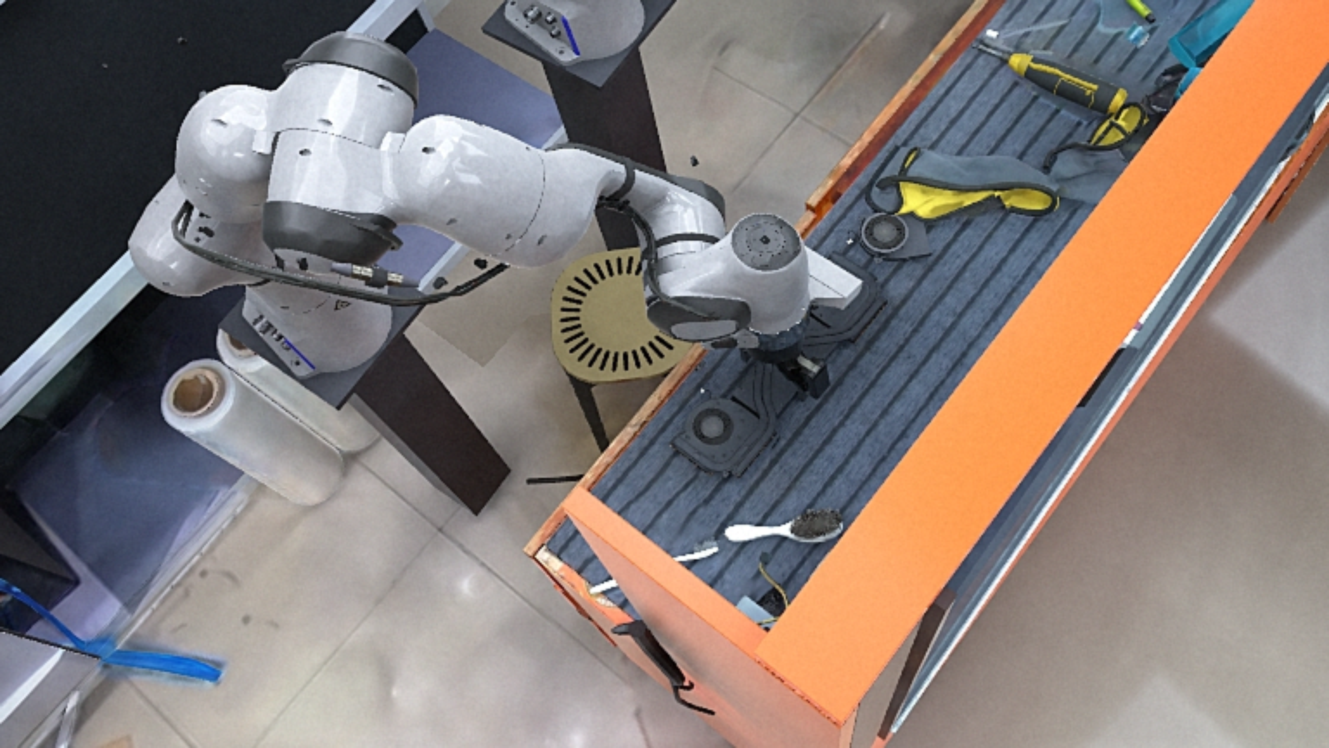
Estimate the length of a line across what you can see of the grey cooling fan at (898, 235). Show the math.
Physical size ≈ 9.0 cm
Opposite edges: (860, 241), (925, 231)
Size in pixels = √((925 - 860)² + (241 - 231)²) = 66 px
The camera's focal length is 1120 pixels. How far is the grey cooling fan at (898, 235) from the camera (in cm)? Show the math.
Distance from the camera = focal length · physical size / size in pixels = 1120 · 9.0 / 66 = 152.7 cm
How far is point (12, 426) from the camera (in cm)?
233.8
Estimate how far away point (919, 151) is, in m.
1.54
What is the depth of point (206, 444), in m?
1.96
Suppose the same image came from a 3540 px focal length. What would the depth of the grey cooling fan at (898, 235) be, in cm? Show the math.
Distance from the camera = focal length · physical size / size in pixels = 3540 · 9.0 / 66 = 482.7 cm
